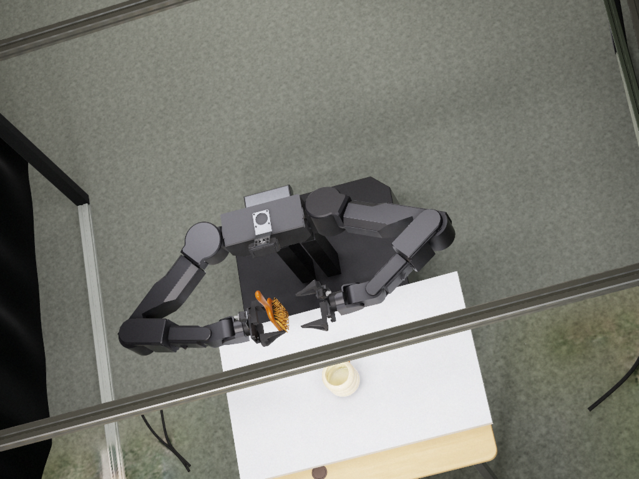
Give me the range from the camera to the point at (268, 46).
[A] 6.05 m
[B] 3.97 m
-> A
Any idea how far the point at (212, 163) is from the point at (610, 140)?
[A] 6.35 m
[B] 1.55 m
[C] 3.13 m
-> B
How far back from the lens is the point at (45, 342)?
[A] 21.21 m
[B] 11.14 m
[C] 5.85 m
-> C
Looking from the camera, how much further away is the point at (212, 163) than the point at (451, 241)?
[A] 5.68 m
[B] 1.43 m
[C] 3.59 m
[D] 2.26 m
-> B
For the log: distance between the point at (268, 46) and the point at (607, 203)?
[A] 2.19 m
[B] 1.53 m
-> B
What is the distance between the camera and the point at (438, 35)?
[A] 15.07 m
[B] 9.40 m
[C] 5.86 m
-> C
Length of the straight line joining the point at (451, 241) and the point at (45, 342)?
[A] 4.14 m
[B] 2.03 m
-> B
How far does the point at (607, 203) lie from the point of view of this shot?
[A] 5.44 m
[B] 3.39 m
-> A
